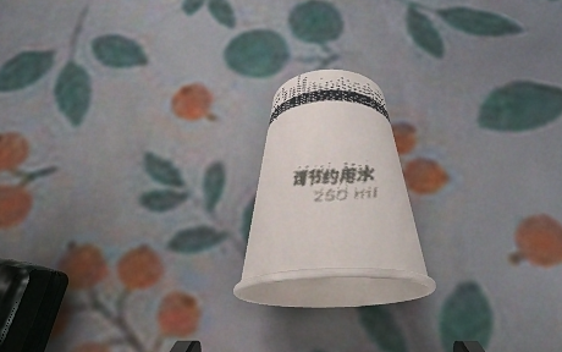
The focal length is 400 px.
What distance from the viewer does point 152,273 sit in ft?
0.647

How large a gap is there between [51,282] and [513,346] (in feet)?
0.697

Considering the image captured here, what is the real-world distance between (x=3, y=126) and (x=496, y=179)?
0.261 m

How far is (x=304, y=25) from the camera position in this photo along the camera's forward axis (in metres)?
0.231

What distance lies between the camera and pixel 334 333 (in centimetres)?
17.9

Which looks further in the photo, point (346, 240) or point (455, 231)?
point (455, 231)

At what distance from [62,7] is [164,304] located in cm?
18.4

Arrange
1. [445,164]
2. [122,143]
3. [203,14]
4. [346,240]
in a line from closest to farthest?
[346,240] → [445,164] → [122,143] → [203,14]

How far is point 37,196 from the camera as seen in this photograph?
21.6 centimetres

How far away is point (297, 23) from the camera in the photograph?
0.232m

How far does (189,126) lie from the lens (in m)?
0.219

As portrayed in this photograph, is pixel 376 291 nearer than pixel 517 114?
Yes

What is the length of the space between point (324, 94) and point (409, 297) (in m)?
0.091

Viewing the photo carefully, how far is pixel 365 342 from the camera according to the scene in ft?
0.579

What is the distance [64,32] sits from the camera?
0.803ft

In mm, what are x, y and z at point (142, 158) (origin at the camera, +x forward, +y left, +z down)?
(216, 71, -9)

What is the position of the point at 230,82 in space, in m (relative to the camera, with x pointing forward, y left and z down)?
(0.224, 0.027, -0.051)
